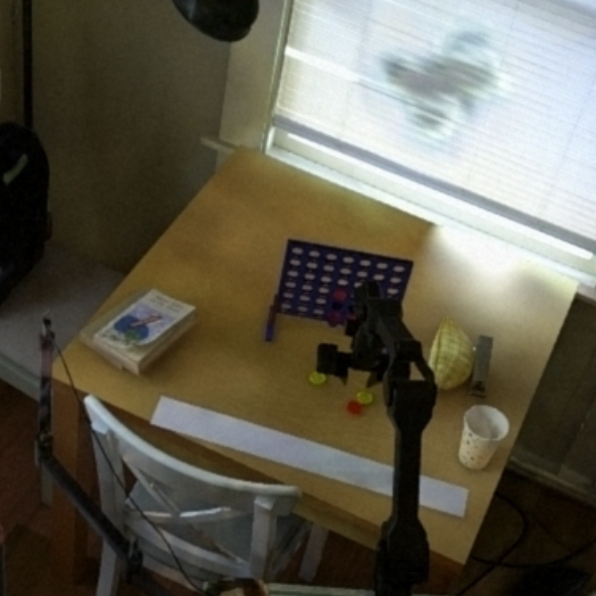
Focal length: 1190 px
Question: How wide is the white speckled paper cup at <485, 420>, for grasping purposes? Roughly is fine. Spell it out.
Answer: eight centimetres

Question: How much does the white speckled paper cup at <485, 420> measure along its longest side? Roughly is fine. Spell it out.
Answer: twelve centimetres

Question: How far apart are the grey stapler at <482, 356> and the blue board at <366, 256> in real space, point to point? Roughly is fine. Spell it out.
Answer: thirty-five centimetres

